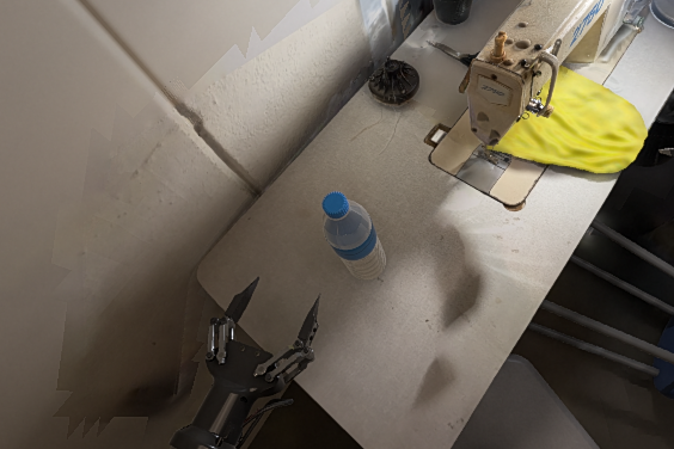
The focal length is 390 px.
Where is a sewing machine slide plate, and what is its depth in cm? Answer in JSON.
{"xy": [472, 174], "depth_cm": 69.7}
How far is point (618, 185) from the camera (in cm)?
144.2
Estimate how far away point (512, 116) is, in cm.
54.9
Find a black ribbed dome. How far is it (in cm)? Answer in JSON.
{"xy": [391, 87], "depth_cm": 78.1}
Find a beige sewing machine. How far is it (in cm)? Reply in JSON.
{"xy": [589, 13], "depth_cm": 56.3}
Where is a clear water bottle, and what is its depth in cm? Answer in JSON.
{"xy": [353, 248], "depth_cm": 50.4}
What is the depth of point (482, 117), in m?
0.597
